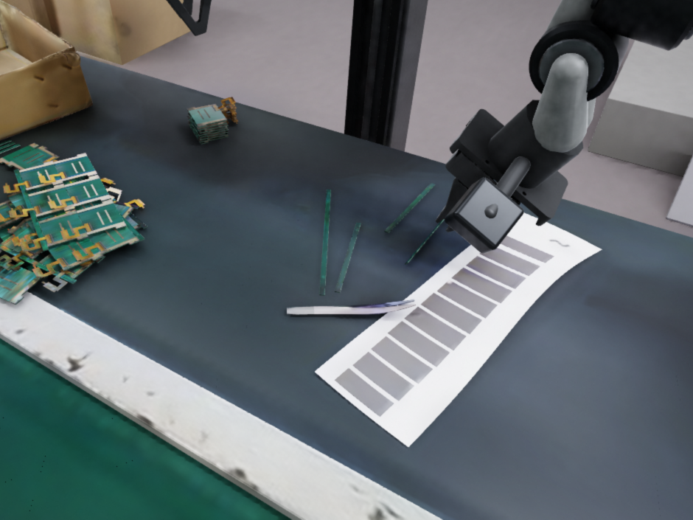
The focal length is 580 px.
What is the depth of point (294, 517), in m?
0.391
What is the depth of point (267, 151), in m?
0.730
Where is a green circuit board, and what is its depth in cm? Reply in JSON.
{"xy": [96, 221], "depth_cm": 59.9}
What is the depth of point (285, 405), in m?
0.454
